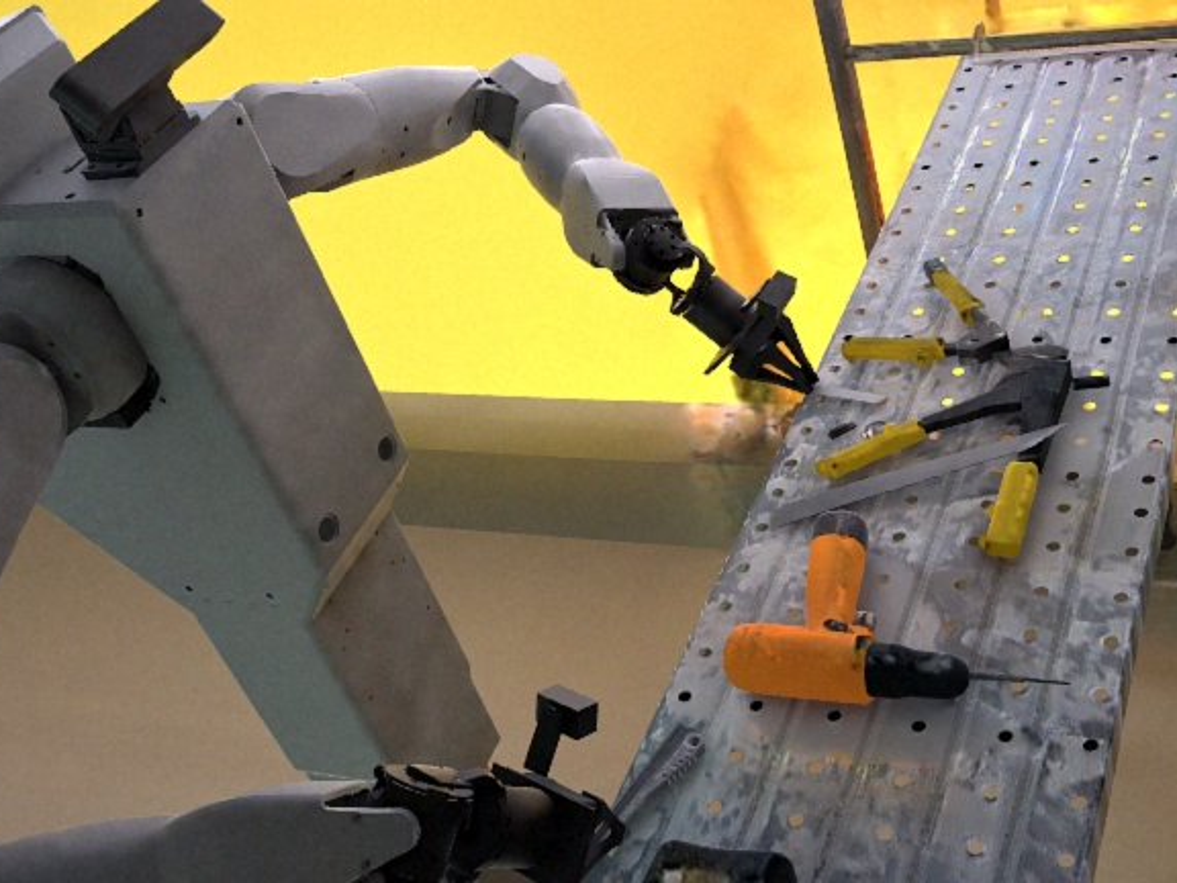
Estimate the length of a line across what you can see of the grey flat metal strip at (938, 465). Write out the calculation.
Actual span ≈ 28.0 cm
Endpoints: (780, 515), (1064, 427)
Span in the image = sqrt((1064 - 780)^2 + (515 - 427)^2) = 297 px
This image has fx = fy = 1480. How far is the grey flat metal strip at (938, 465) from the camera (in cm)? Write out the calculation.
Distance from the camera = focal length * actual span / span in the image = 1480 * 28.0 / 297 = 139.5 cm
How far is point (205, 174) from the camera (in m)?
1.27
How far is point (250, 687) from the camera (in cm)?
163.0
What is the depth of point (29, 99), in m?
1.29
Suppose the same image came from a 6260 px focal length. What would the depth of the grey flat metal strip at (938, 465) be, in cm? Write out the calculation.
Distance from the camera = focal length * actual span / span in the image = 6260 * 28.0 / 297 = 590.2 cm
